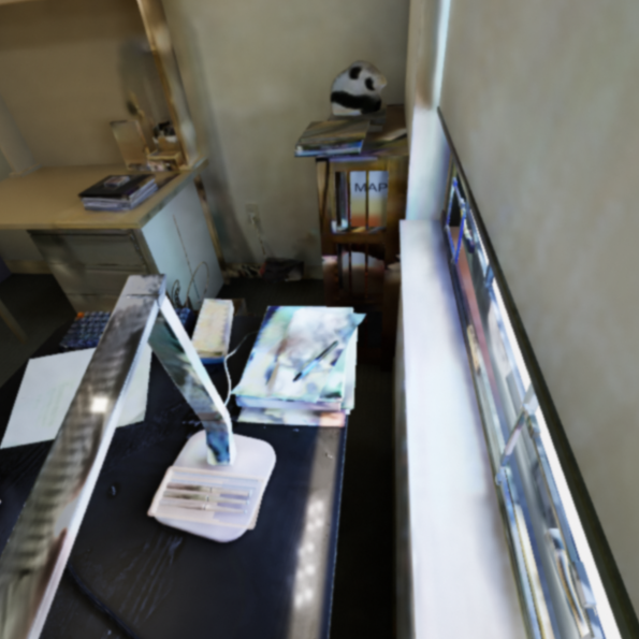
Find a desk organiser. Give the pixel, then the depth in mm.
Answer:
[170, 147], 1952 mm

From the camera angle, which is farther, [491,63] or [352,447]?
[352,447]

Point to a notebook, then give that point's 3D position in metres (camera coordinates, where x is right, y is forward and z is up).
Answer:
[331, 407], at (0.022, 0.758, -0.168)

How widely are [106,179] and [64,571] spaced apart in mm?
1627

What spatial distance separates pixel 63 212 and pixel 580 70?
189.5 cm

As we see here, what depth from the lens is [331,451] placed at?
0.710m

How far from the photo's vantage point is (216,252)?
236.5 cm

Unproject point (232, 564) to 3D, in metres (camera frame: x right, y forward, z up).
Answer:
(-0.128, 0.577, -0.358)

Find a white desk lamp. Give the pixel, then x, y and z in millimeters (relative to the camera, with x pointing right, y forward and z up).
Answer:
(62,489), at (-192, 293, -127)

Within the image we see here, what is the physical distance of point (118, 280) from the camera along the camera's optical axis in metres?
1.770

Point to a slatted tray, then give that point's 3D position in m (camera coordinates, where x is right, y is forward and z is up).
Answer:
(156, 509), at (-0.264, 0.635, -0.307)

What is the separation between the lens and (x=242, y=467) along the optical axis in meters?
0.685

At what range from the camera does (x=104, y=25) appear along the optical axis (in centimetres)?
175.3

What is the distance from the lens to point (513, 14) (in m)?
0.434

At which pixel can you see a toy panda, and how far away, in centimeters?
(351, 93), 141.5 centimeters

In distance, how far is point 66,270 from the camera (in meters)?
1.784

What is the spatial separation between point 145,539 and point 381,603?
32.88 inches

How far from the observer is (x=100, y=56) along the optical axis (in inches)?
72.23

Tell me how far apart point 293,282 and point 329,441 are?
180.0 cm

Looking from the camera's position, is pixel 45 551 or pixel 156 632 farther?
pixel 156 632

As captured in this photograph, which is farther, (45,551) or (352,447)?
(352,447)

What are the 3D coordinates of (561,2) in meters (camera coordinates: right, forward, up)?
(0.188, 0.314, 0.247)
